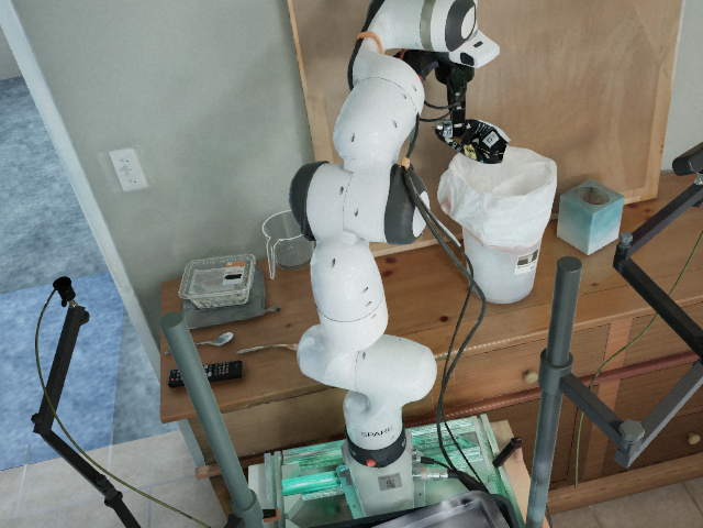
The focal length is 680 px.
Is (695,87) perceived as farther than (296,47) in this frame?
Yes

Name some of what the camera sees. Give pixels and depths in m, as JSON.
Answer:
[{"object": "tissue box", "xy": [578, 213], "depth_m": 1.696}, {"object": "white plastic bag", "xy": [519, 218], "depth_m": 1.423}, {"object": "black white packet", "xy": [468, 145], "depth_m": 1.437}]

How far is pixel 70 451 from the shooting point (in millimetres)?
1212

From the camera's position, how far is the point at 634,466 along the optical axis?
2.113m

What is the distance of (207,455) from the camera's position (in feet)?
5.491

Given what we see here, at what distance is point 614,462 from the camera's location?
81.58 inches

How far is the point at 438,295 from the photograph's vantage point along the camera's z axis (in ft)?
5.515

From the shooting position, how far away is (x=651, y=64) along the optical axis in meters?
1.651

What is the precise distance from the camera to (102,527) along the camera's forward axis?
89.40 inches

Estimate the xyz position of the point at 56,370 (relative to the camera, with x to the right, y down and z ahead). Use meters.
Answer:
(-0.541, 0.194, 1.245)

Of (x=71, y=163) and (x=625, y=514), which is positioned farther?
(x=625, y=514)

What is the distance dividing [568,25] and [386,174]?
0.849 metres

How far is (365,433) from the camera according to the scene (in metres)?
1.272

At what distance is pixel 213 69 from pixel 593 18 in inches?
34.62

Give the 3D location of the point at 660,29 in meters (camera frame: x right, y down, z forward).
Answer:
(0.731, -0.555, 1.605)

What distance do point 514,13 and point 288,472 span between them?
1.126 meters

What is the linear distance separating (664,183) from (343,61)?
102.4cm
